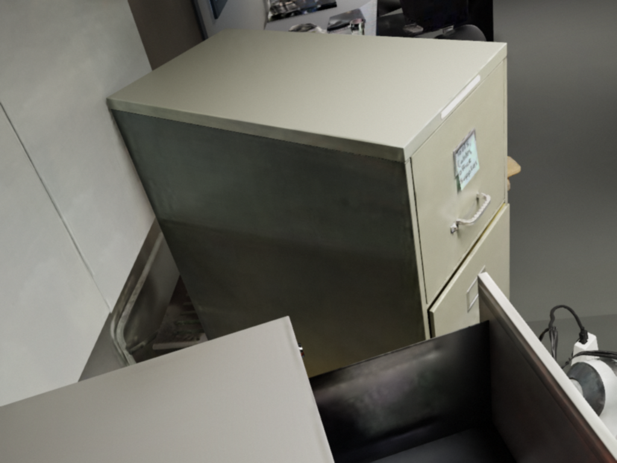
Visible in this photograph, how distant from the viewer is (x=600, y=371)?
3.093ft

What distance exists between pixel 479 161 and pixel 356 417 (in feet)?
1.716

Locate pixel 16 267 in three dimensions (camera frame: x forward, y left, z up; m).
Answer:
(0.939, 0.445, -0.055)

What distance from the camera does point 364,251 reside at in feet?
3.512

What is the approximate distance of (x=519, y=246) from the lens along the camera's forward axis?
10.274 ft

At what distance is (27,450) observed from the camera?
69.3 centimetres

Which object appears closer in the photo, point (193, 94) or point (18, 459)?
point (18, 459)

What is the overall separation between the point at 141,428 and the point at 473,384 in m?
0.477

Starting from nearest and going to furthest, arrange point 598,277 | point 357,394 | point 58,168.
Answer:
point 357,394
point 58,168
point 598,277

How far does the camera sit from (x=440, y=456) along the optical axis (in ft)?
3.057

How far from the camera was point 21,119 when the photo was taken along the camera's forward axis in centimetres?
99.2

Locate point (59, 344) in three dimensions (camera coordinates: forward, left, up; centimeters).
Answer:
(102.9, 41.5, -18.9)

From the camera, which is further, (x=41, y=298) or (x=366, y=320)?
(x=366, y=320)

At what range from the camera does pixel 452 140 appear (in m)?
1.008

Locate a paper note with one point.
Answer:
(463, 157)

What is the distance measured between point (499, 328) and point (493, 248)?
495mm

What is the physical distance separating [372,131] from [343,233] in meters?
0.212

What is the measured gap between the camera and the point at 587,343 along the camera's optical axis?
3.504 ft
